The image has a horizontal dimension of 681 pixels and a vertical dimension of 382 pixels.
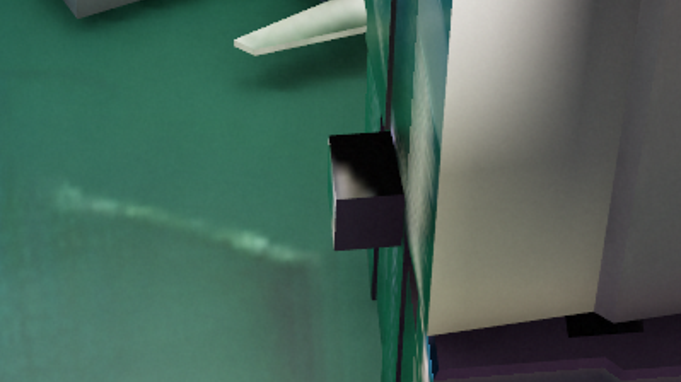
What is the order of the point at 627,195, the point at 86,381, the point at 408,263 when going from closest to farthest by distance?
the point at 627,195 < the point at 408,263 < the point at 86,381

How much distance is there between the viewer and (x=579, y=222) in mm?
677

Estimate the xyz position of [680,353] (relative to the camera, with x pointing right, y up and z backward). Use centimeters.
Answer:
(6.0, -2.9, -70.3)

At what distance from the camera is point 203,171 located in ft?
2.840

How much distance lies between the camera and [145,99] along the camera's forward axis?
0.874 m

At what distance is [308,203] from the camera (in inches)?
33.94

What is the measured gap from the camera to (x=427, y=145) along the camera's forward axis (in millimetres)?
664

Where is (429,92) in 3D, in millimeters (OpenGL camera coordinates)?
(14, 16, -652)

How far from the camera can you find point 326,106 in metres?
0.874

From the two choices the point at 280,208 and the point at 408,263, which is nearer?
the point at 408,263

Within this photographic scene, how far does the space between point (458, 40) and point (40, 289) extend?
250 millimetres

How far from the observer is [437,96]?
642mm

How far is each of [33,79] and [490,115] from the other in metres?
0.254

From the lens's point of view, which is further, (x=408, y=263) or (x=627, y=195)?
(x=408, y=263)

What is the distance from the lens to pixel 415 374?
742 mm

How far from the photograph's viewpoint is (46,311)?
2.783 feet

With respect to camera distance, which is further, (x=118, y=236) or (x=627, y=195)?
(x=118, y=236)

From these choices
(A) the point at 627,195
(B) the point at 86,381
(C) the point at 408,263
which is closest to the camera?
(A) the point at 627,195

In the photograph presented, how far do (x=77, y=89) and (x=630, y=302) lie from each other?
21.0 cm

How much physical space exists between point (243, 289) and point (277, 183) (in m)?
0.027

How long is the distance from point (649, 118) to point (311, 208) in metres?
0.225

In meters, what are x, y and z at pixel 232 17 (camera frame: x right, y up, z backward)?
(-0.024, 0.038, -0.885)

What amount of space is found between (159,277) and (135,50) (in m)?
0.057
